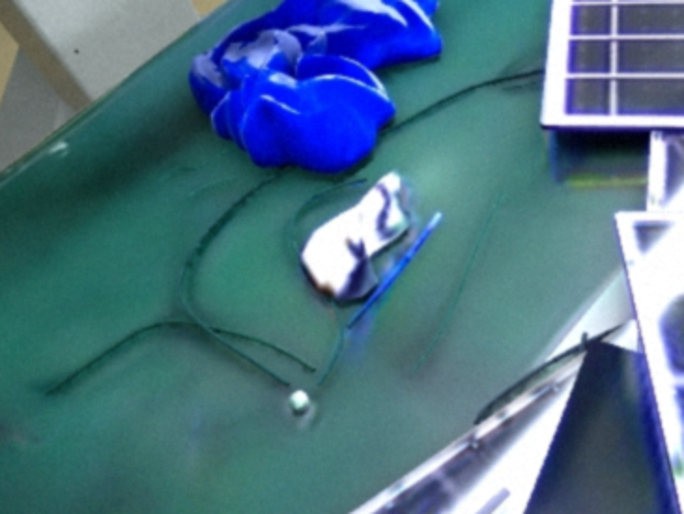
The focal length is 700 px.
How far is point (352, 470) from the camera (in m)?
0.315
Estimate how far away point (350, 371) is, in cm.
34.4
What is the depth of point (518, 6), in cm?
47.5
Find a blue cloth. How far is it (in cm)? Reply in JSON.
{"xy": [318, 99], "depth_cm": 40.6}
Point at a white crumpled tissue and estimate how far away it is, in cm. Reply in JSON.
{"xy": [335, 266], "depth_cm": 36.9}
